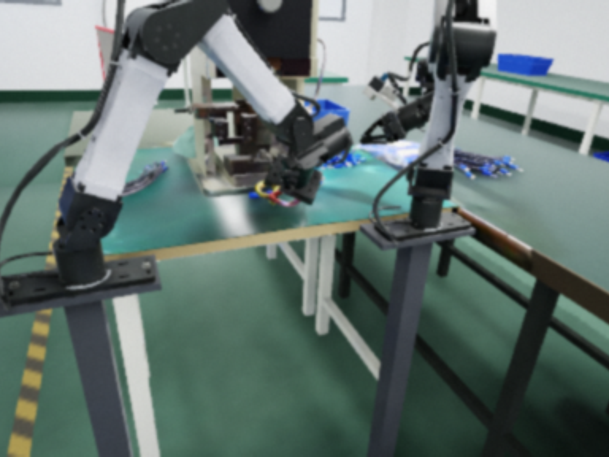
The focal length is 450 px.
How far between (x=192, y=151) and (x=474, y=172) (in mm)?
803

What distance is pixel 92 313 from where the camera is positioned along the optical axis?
698 mm

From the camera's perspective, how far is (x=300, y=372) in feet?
5.343

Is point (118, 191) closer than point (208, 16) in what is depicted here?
No

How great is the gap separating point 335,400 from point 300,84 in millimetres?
1033

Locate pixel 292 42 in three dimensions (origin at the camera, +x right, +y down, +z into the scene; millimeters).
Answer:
(-25, -398, 955)

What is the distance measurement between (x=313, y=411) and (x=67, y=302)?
1.025 m

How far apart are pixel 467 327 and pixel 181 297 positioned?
49.60 inches

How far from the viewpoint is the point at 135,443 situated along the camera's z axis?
134.9 centimetres

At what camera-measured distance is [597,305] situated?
2.441ft

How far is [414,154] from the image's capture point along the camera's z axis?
4.278 feet

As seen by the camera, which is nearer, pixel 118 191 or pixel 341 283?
pixel 118 191

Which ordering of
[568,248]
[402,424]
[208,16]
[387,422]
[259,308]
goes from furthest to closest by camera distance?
[259,308] > [402,424] > [387,422] > [568,248] > [208,16]

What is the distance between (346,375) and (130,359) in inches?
34.93

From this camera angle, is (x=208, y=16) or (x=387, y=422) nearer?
(x=208, y=16)

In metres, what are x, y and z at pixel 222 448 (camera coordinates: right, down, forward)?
(-0.242, 0.654, 1.340)

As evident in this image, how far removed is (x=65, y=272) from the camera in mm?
648

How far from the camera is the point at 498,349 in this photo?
1768mm

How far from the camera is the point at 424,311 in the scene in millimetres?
1983

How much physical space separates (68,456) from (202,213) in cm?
89.9

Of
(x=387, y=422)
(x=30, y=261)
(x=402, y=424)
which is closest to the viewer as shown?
(x=387, y=422)

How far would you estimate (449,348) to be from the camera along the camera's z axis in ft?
5.801

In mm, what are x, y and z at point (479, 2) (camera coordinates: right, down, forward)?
(268, -344, 669)
